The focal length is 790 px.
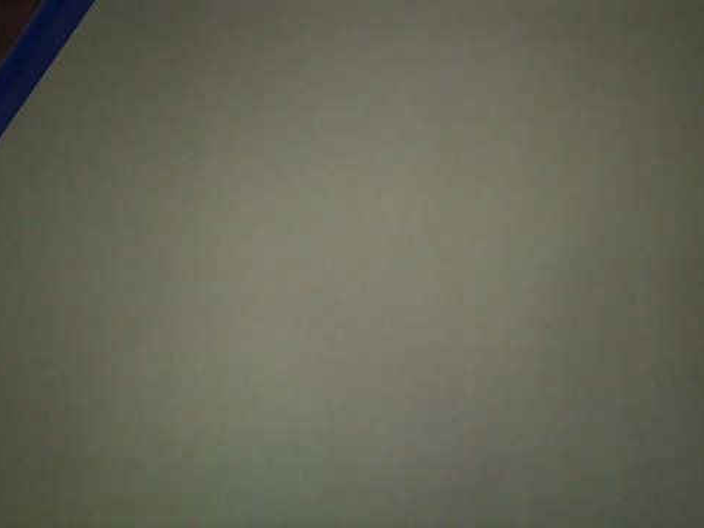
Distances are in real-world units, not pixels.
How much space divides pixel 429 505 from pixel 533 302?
0.035 metres

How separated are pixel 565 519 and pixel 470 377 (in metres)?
0.027

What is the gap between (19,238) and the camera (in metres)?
0.114

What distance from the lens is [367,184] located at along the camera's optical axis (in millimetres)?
109

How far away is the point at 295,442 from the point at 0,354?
46 millimetres

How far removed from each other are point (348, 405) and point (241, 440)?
1.7cm

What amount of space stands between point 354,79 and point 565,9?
2.9cm

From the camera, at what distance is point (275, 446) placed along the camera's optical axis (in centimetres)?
11.9

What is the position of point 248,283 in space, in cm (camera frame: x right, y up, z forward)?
(-1.5, -0.3, 11.4)

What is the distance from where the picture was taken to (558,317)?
0.112 metres

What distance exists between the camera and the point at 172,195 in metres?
0.111

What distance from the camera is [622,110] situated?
10.5 centimetres

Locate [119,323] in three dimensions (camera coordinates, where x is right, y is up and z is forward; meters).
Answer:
(-0.034, -0.009, 0.116)

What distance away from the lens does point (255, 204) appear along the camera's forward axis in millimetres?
111

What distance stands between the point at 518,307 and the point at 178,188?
5.1 centimetres

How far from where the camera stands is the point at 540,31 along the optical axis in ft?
0.340

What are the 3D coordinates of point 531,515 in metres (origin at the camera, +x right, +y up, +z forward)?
(0.027, -0.038, 0.119)

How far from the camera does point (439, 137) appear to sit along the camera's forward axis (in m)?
0.108
